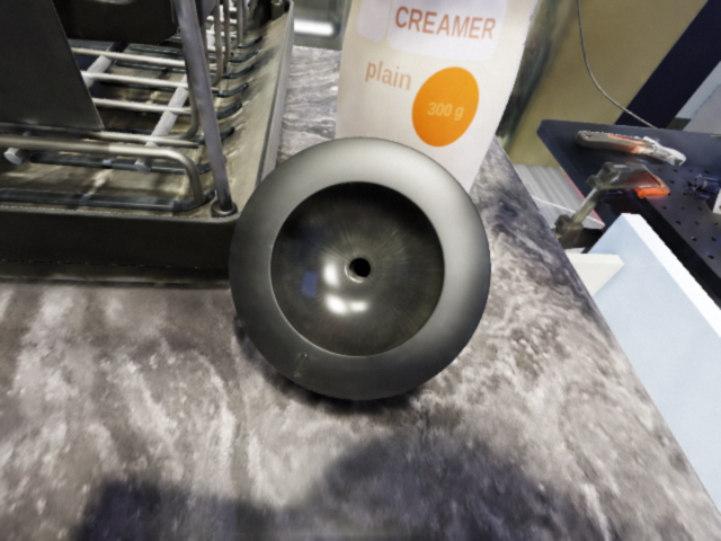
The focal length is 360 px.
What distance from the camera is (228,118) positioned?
236 millimetres

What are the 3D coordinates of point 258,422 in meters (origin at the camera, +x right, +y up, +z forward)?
(-0.039, -0.057, 0.136)

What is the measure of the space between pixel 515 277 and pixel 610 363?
60 millimetres

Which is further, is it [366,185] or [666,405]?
[666,405]

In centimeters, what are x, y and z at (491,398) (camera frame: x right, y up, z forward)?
(5.6, -5.5, 15.5)

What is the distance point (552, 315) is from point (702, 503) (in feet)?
0.292

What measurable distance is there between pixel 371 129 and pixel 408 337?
0.271ft

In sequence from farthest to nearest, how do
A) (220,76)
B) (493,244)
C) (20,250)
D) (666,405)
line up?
(666,405), (493,244), (220,76), (20,250)

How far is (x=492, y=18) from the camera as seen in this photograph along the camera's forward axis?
11.4cm

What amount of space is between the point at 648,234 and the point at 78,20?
42.3 cm

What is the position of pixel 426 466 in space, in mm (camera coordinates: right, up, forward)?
(25, -73, 134)

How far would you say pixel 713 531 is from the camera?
0.436 feet

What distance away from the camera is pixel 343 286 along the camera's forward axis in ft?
0.454

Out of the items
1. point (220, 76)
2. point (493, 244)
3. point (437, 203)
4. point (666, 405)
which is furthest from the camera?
point (666, 405)

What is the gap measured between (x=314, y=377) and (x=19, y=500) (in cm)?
9.8

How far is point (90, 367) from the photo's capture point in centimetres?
14.1

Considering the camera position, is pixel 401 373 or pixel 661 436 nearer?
pixel 401 373

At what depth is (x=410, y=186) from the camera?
120 millimetres

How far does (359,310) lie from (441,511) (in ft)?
0.246

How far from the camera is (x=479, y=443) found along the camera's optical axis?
142mm

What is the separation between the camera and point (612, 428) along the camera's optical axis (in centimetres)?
15.3

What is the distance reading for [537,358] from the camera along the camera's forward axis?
0.561 ft
